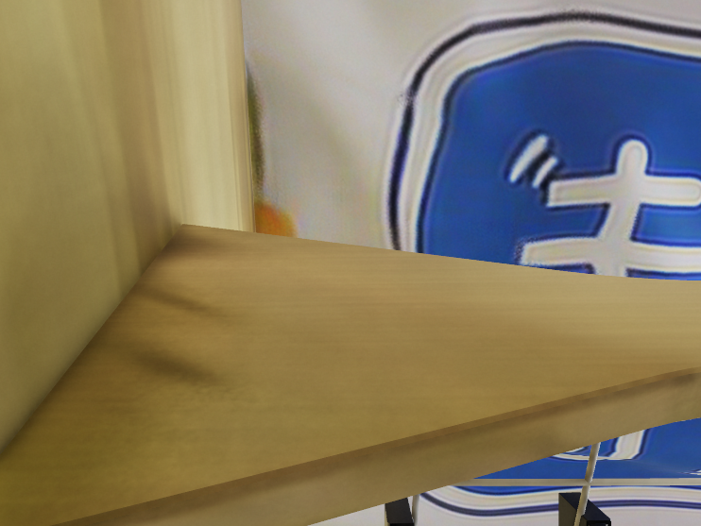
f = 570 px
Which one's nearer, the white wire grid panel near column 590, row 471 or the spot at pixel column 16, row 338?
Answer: The spot at pixel column 16, row 338
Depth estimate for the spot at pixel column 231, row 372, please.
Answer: 4.5 inches
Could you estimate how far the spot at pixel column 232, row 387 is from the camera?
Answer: 4.3 inches
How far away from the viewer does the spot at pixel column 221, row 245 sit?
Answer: 7.1 inches
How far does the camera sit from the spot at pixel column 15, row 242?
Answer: 3.8 inches
